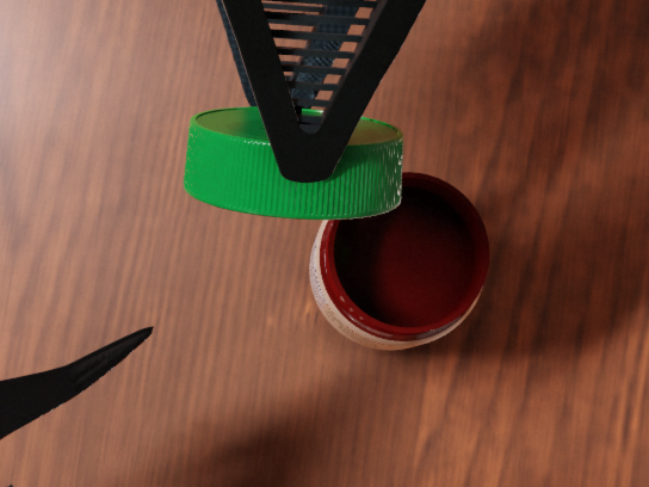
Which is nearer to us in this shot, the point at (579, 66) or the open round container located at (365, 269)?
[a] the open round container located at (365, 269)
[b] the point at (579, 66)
a
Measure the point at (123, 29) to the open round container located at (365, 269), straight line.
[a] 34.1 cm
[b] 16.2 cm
b
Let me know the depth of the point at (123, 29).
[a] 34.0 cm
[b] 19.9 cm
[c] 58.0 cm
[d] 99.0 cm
c
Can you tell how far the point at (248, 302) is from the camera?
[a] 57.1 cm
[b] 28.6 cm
a
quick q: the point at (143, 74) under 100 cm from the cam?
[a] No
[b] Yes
b
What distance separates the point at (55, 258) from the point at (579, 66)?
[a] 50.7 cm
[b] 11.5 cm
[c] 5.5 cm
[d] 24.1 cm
d
